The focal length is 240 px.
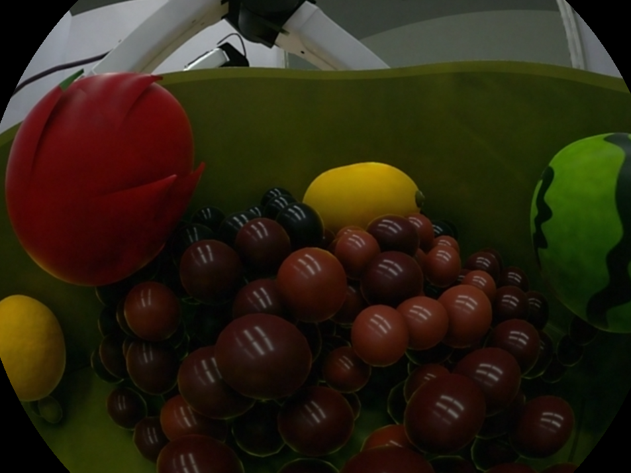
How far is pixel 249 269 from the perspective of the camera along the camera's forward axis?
0.265 feet

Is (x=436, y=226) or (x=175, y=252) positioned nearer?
(x=175, y=252)

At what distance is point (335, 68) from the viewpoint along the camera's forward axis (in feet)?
0.77

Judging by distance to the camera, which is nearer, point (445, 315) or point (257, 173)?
point (445, 315)

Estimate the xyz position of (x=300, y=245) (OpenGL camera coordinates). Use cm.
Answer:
(-0.6, -0.4, -9.6)

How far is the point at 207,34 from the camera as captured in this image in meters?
0.72

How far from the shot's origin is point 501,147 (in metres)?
0.11

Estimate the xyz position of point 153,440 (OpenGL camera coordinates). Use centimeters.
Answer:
(-5.6, -6.8, -4.4)

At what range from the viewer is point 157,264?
101 millimetres

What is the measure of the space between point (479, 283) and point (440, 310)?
3.2cm

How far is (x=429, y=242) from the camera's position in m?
0.11

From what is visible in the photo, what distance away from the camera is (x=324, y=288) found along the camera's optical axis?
0.06m

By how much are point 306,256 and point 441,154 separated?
0.448ft

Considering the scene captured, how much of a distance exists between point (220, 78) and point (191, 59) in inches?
40.57

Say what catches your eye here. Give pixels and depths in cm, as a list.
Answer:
- grapes (209, 256): 6.5 cm
- red fruit (108, 181): 4.5 cm

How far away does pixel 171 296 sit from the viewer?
69 mm

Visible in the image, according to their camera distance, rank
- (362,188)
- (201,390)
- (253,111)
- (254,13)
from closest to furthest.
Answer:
(201,390) → (362,188) → (253,111) → (254,13)

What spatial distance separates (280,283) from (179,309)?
0.134 feet
